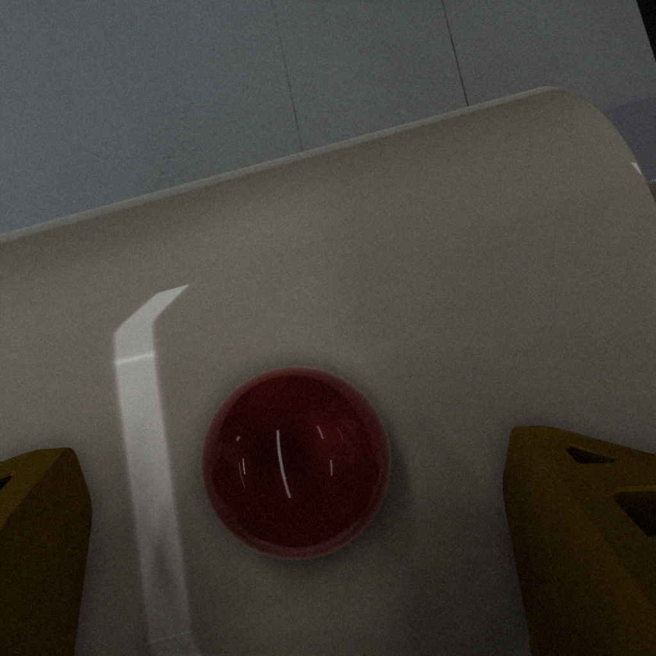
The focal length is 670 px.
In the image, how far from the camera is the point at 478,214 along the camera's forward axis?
115 mm

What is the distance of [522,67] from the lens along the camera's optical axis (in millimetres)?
357

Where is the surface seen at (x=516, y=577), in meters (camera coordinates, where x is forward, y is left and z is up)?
(0.104, -0.029, -0.039)

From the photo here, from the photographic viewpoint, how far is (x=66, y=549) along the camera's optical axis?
0.286ft

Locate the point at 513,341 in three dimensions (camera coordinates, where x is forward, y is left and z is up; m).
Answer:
(0.110, -0.031, -0.002)

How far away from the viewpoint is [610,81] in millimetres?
356

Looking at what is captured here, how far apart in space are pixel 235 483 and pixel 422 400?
36 millimetres

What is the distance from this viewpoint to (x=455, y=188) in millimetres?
117

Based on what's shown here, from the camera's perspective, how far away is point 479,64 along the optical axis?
1.172ft

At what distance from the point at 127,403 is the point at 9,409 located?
1.9cm

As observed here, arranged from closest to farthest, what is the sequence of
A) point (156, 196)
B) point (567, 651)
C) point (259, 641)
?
point (567, 651) → point (259, 641) → point (156, 196)

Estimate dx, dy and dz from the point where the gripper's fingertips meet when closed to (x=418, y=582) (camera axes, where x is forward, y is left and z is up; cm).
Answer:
(0.8, -1.8, -2.1)

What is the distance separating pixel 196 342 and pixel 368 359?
1.12 inches

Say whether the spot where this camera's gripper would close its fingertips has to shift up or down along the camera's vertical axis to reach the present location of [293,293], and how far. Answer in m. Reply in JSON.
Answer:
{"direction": "up", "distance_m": 0.024}

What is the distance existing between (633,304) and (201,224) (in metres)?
0.076

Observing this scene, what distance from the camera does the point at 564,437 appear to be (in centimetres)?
8.7

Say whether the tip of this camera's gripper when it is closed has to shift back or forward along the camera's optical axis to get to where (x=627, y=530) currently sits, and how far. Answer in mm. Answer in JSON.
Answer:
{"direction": "back", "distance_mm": 31}

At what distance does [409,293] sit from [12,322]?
0.067m

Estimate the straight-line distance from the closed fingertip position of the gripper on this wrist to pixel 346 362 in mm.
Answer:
21

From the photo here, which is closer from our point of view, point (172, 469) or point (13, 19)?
point (172, 469)

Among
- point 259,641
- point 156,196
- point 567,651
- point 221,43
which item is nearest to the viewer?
point 567,651

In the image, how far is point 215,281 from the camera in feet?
0.369

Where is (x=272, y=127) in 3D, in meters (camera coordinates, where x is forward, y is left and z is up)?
(0.349, 0.029, 0.105)

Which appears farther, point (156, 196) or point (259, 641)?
point (156, 196)

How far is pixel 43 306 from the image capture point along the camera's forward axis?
4.43 inches

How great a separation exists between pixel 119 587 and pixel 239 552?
0.019m
